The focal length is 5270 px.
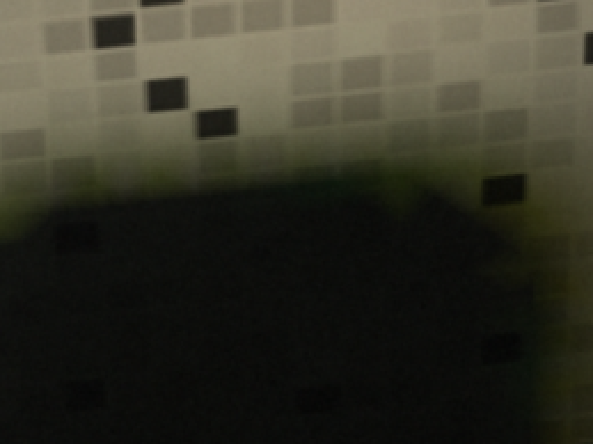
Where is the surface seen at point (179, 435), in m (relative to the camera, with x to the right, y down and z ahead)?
(-0.090, 0.164, 4.048)

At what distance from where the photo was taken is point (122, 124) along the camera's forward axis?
3.806 meters

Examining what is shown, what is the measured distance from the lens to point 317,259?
3935 mm

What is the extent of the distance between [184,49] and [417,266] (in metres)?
0.302

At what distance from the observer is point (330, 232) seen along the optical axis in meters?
3.917

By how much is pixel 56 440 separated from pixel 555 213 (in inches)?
16.69

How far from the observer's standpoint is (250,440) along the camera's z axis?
406.4cm

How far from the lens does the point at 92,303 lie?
3.931 metres

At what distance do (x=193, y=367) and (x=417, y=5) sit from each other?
0.386m

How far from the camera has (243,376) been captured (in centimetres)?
401.2

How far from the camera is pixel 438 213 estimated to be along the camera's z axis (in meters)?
3.921

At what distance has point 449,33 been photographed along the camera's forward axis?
12.445ft

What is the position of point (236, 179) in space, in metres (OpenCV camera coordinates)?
(-0.044, -0.031, 3.864)

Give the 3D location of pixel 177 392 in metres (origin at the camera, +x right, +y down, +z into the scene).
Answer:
(-0.091, 0.130, 4.013)

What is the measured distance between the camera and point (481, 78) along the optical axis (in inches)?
150.80
